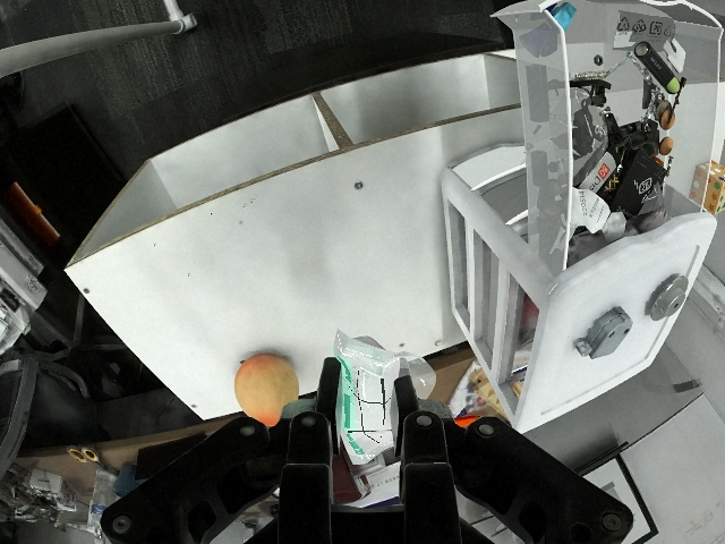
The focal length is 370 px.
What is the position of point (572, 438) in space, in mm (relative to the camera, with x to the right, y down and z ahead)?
(716, 566, 1019)

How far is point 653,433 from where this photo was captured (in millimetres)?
914

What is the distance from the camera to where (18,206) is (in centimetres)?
54.5

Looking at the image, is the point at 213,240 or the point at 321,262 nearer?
the point at 213,240

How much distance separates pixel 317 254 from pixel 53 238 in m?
0.74

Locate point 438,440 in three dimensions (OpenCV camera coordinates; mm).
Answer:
(22, 48, 96)

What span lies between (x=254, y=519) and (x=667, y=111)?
1424 mm

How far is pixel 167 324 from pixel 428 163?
312mm

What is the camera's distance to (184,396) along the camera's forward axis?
429 mm

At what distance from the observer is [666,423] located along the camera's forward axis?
91.8cm

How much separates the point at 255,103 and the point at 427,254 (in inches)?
16.26

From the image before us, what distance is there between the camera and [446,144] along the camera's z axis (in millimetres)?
301

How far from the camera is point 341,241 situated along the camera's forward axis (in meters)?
0.34

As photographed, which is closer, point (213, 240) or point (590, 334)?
point (590, 334)

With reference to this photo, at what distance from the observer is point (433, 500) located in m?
0.07

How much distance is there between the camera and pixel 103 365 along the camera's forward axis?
1.41 metres

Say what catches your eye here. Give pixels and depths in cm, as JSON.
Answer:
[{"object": "battery", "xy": [659, 73], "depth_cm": 16.0}, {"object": "paper slip", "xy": [582, 212], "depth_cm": 19.1}, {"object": "metal pulley", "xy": [670, 305], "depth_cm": 20.5}]

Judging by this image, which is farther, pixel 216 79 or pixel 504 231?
pixel 216 79
